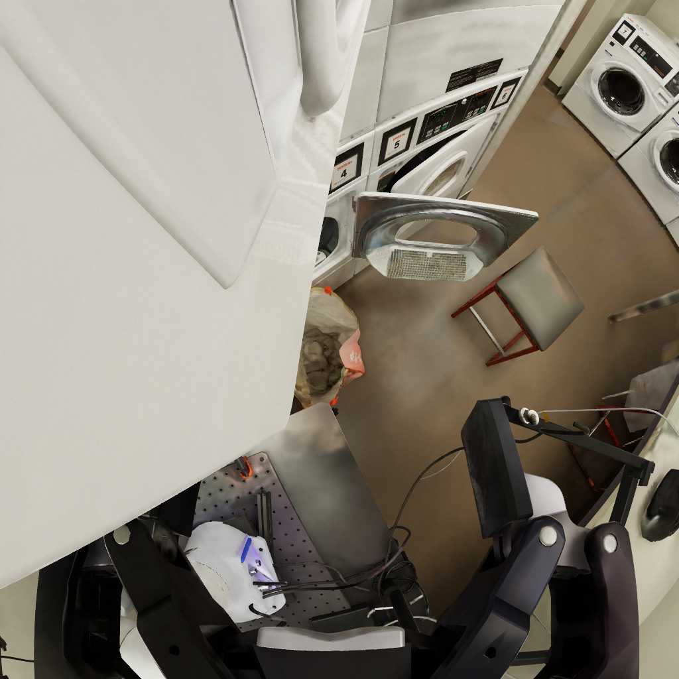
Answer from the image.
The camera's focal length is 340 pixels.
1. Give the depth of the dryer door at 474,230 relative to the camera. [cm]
It's 105.6 cm away.
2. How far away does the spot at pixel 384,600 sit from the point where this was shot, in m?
Maybe 0.556 m.
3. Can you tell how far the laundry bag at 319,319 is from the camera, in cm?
I'd estimate 150.9 cm.
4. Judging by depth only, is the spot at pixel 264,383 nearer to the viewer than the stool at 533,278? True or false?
True
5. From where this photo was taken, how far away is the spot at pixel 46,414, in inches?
It's 1.0 in away.
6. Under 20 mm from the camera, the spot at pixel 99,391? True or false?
False
